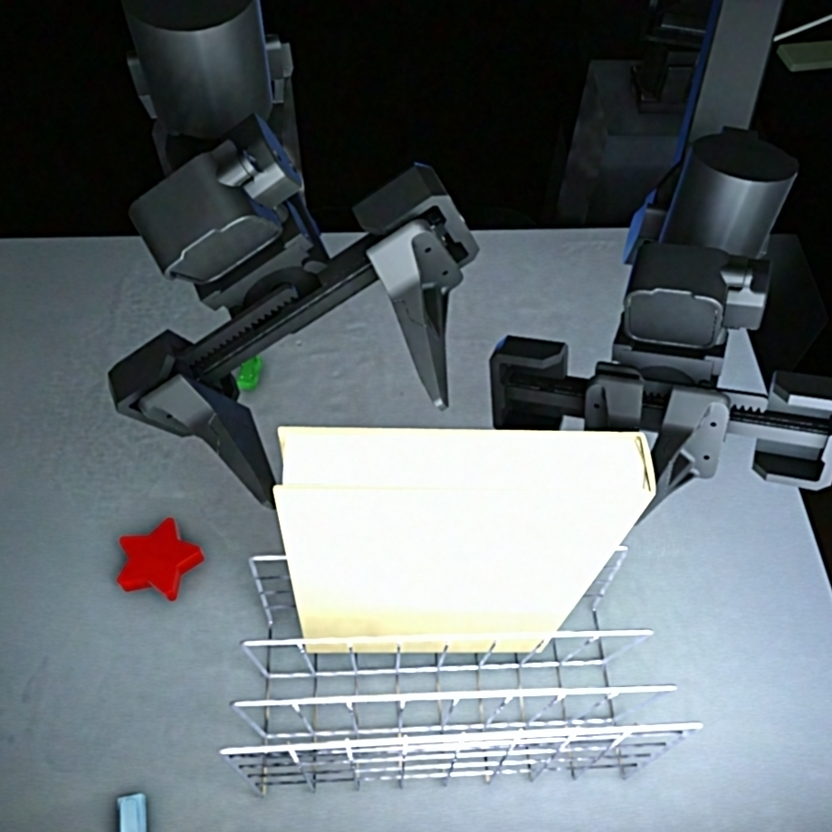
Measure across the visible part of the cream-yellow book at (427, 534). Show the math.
Physical size ~ 16.1 cm
Edges: (282, 532), (621, 537)
Apparent size = sqrt((621 - 282)**2 + (537 - 532)**2) = 339 px
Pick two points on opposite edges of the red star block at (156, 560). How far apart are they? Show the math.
Physical size ~ 5.5 cm
Edges: (124, 591), (180, 538)
Apparent size = sqrt((180 - 124)**2 + (591 - 538)**2) = 77 px
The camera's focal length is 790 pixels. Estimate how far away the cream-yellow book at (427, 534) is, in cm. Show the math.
Depth = focal length * physical size / apparent size = 790 * 16.1 / 339 = 37.5 cm
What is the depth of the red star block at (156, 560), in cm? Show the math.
Depth = focal length * physical size / apparent size = 790 * 5.5 / 77 = 56.4 cm
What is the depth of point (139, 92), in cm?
40.3
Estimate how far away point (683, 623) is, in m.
0.58
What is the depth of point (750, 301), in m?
0.39
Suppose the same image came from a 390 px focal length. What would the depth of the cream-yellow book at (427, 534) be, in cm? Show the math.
Depth = focal length * physical size / apparent size = 390 * 16.1 / 339 = 18.5 cm
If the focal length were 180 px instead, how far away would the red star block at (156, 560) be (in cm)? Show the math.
Depth = focal length * physical size / apparent size = 180 * 5.5 / 77 = 12.9 cm
